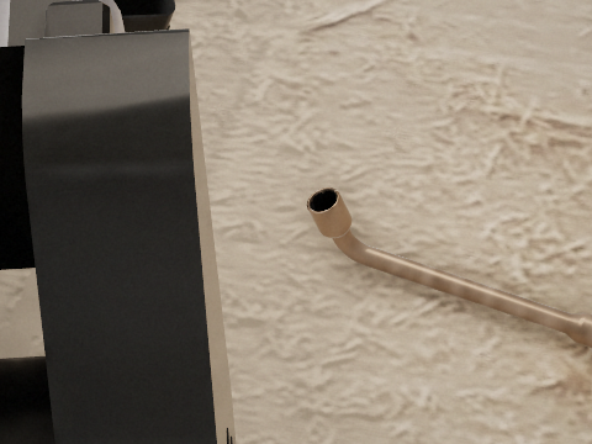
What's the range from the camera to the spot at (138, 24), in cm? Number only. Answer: 70.8
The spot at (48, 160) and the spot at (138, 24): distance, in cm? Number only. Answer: 33.0
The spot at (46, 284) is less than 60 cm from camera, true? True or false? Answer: True.
